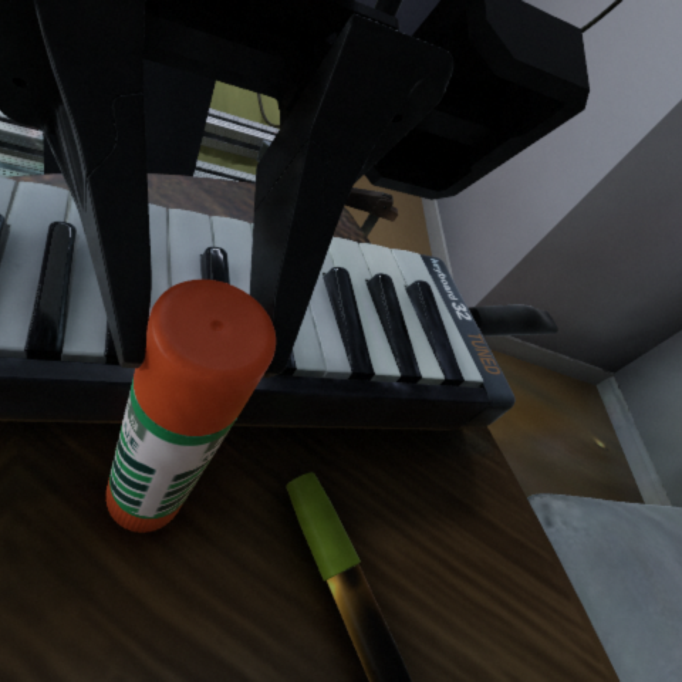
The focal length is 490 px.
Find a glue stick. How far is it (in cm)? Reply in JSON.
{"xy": [147, 466], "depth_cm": 12.0}
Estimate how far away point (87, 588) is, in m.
0.15
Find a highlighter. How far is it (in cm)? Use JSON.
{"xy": [355, 588], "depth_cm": 16.4}
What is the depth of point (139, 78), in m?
0.09
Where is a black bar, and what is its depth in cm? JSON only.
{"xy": [533, 326], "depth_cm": 26.8}
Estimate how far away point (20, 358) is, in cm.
14.4
